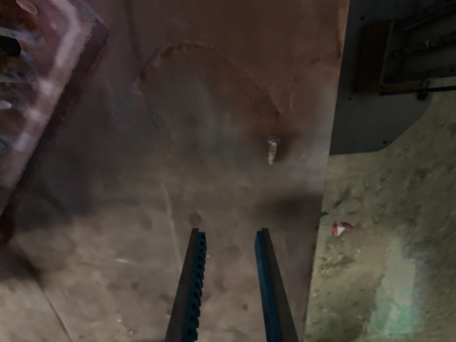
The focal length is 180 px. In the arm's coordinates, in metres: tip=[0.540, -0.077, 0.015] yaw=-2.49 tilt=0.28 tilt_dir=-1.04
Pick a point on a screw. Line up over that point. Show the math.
Screw: pixel (271, 158)
Spot straight below the gripper: (228, 218)
Gap right in the picture ≈ 0.025 m
Gap up in the picture ≈ 0.045 m
Picture right, in the arm's axes = (cos(yaw), sin(yaw)) = (cos(-2.49), sin(-2.49)) = (-0.795, -0.606)
Picture up, in the arm's axes = (-sin(yaw), cos(yaw)) = (0.606, -0.795)
Move = gap right × picture right + gap up × picture up = 0.025 × (-0.795, -0.606) + 0.045 × (0.606, -0.795) = (0.007, -0.051) m
Goal = tip + move = (0.540, -0.077) + (0.007, -0.051) = (0.547, -0.128) m
Distance to move = √(0.007² + (-0.051)²) = 0.051 m
Lined up to begin with (within 0.02 m)? 0.051 ≥ 0.02, so no
